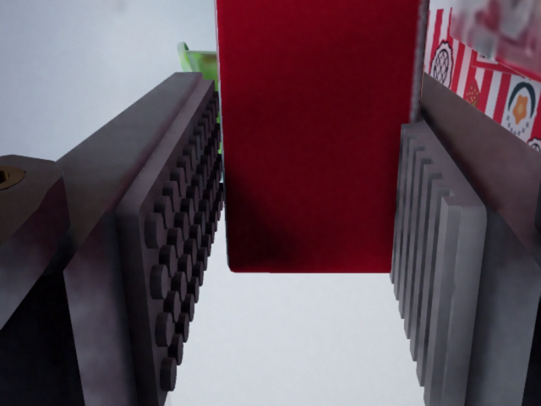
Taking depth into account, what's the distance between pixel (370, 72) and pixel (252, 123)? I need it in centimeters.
1.5 centimeters
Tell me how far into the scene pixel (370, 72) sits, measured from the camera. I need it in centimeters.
7.2 centimeters
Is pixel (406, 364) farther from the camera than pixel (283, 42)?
yes
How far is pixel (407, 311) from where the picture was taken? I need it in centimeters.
7.1 centimeters
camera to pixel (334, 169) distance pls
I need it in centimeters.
7.8 centimeters
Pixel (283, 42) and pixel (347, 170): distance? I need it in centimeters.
1.7 centimeters
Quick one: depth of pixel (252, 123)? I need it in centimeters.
7.5 centimeters
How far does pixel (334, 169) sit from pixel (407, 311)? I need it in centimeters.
1.9 centimeters
